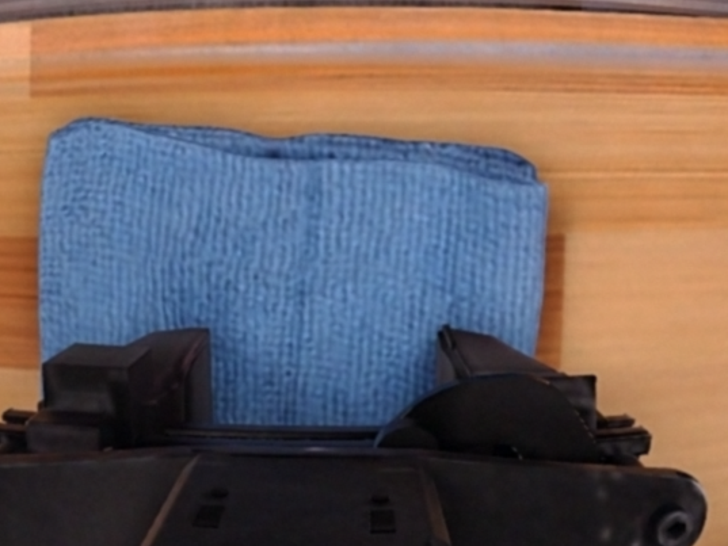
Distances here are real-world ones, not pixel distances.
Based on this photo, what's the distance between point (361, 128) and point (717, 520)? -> Approx. 133 mm.
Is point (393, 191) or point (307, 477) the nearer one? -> Point (307, 477).
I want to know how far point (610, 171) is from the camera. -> Approx. 149 mm.
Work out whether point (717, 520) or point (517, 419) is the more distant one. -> Point (717, 520).
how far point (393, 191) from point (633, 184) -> Approx. 54 mm.
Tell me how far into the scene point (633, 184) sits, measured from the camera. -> Approx. 150 mm.
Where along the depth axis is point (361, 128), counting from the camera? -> Approx. 147 mm.
